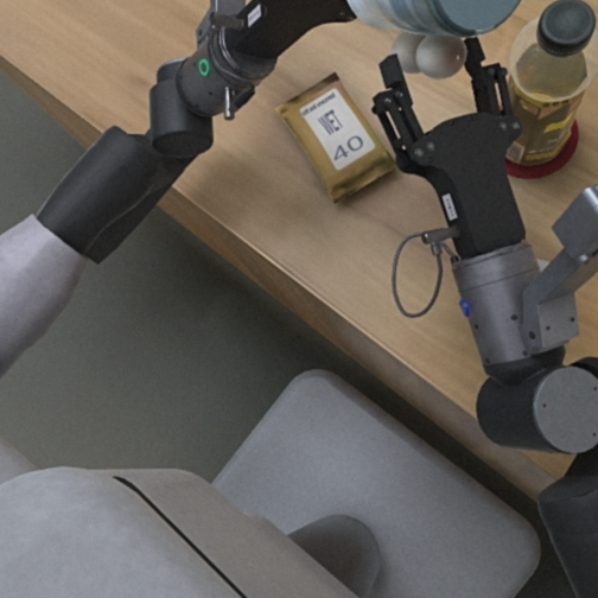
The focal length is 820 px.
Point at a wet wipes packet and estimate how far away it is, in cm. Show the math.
Position in the image: (351, 135)
Endpoints: (307, 155), (366, 118)
Apparent span = sqrt((366 - 307)^2 + (155 - 118)^2) = 70 px
Real span: about 7.2 cm
Depth = focal length * real span / apparent span = 820 * 7.2 / 70 = 84.3 cm
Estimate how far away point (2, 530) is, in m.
0.244
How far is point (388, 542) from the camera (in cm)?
131.0
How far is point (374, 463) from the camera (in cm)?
133.7
